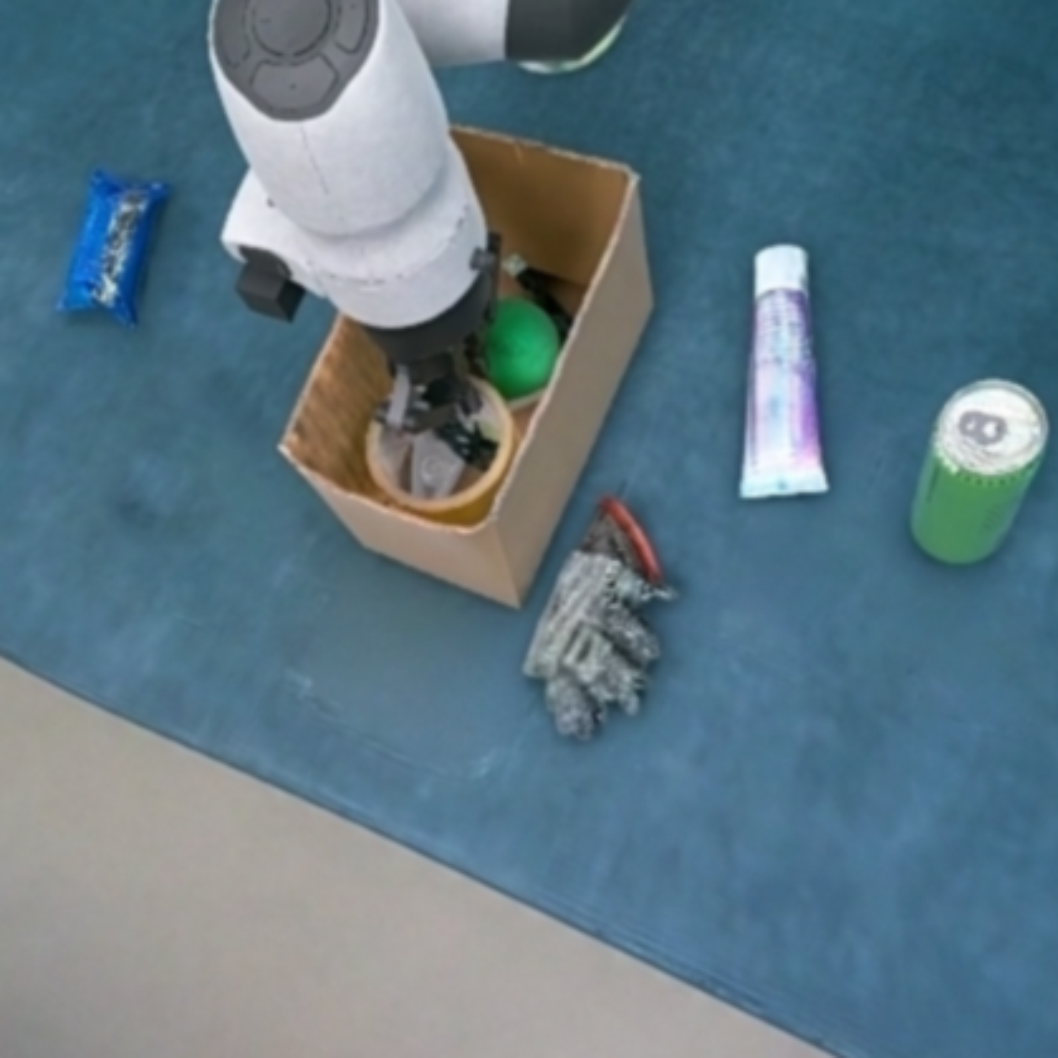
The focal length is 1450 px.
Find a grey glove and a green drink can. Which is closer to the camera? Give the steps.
Grey glove: at (594, 584), depth: about 90.8 cm
Green drink can: at (968, 523), depth: about 82.5 cm
Comparison: 82.5 < 90.8
Answer: green drink can
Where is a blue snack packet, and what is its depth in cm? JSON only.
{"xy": [117, 215], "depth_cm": 104.5}
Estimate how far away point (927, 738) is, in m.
0.88
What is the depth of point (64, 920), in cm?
175.9
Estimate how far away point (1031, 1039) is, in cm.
82.2
